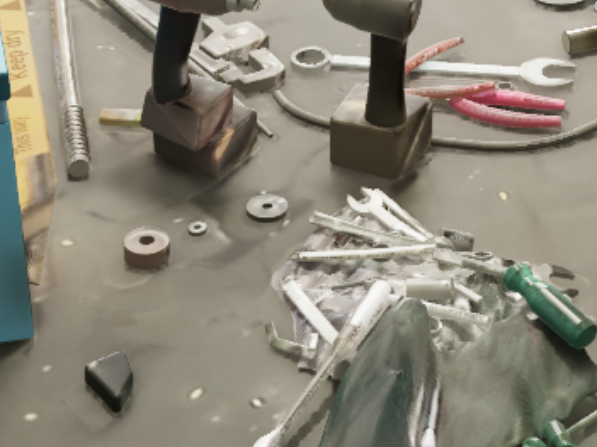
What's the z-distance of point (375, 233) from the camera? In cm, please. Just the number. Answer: 297
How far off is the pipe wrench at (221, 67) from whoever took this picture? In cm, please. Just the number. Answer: 331
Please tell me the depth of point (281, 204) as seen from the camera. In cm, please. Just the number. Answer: 308
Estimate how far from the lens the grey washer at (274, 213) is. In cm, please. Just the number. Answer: 306
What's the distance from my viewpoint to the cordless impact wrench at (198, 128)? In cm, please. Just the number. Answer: 310
